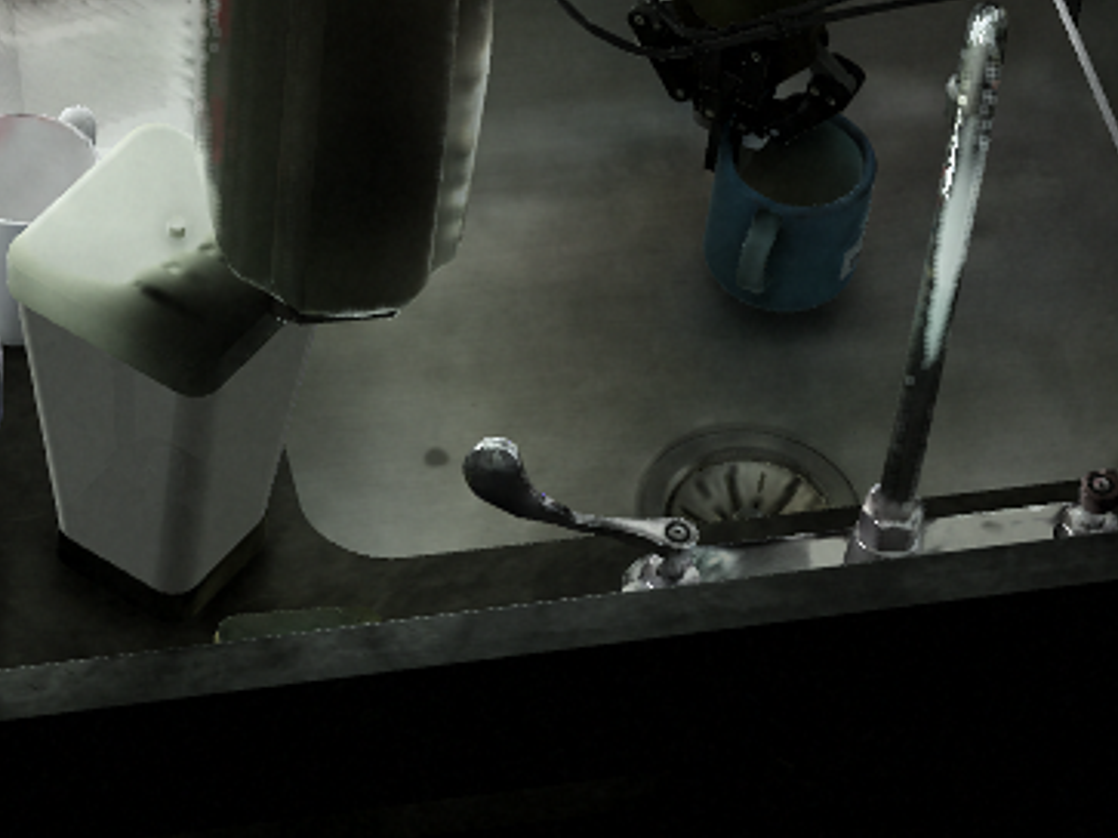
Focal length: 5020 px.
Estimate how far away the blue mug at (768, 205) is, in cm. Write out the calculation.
True size ≈ 8.2 cm
Endpoints: (712, 196), (865, 223)
Size in pixels = √((865 − 712)² + (223 − 196)²) = 155 px
Distance = focal length × true size ÷ size in pixels = 5020 × 8.2 ÷ 155 = 265.6 cm
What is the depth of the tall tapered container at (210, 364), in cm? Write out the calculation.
True size ≈ 12.8 cm
Endpoints: (34, 396), (310, 346)
Size in pixels = √((310 − 34)² + (396 − 346)²) = 280 px
Distance = focal length × true size ÷ size in pixels = 5020 × 12.8 ÷ 280 = 229.5 cm
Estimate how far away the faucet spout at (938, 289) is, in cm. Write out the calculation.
True size ≈ 24.9 cm
Endpoints: (901, 513), (987, 0)
Size in pixels = √((987 − 901)² + (513 − 0)²) = 520 px
Distance = focal length × true size ÷ size in pixels = 5020 × 24.9 ÷ 520 = 240.4 cm
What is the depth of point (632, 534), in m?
2.323
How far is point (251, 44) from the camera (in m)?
1.956
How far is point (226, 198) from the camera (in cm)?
203.0
